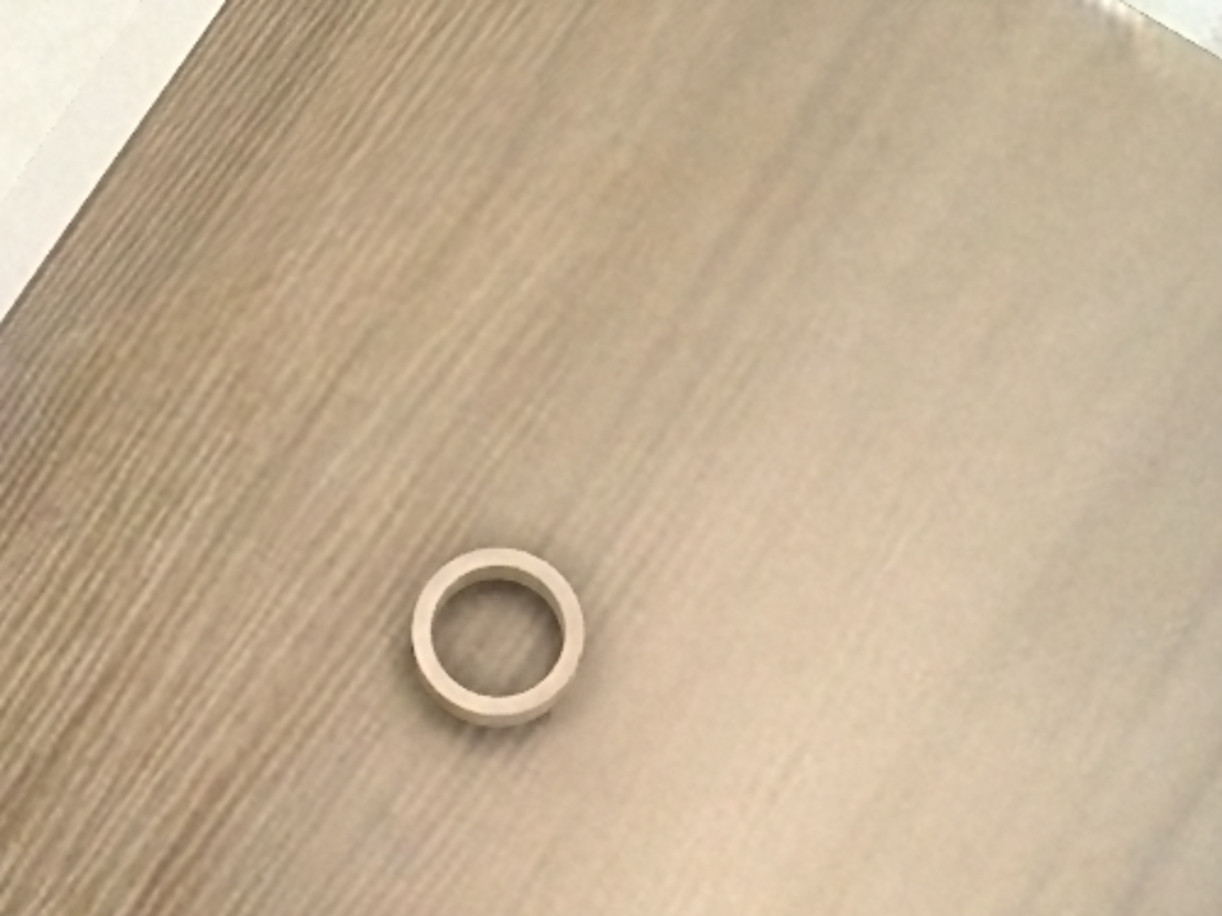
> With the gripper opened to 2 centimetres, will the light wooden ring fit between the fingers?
no
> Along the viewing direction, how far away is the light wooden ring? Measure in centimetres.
about 96.7 centimetres
